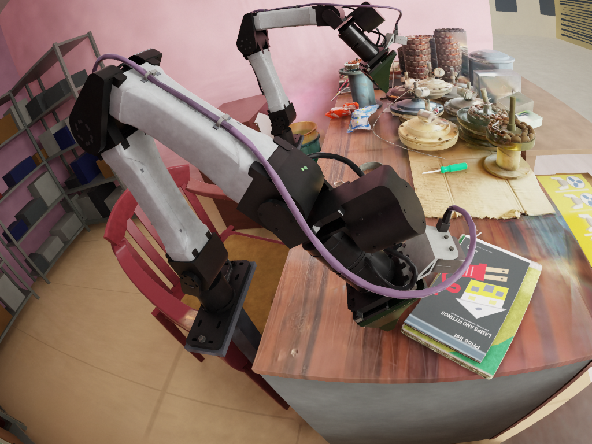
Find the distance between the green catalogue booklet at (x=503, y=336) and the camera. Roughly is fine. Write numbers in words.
thirteen inches
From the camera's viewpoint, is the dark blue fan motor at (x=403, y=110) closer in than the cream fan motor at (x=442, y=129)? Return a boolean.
false
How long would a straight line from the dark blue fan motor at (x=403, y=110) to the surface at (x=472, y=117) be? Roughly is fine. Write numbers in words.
ten inches
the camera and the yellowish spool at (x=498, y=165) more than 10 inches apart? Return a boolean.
true
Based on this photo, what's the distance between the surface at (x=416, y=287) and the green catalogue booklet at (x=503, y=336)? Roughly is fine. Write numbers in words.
seven inches
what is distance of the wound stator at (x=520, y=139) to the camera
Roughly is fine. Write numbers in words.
twenty-one inches
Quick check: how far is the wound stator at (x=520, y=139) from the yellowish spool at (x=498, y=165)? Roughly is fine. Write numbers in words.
five inches
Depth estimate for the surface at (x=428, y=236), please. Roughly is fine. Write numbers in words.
thirteen inches
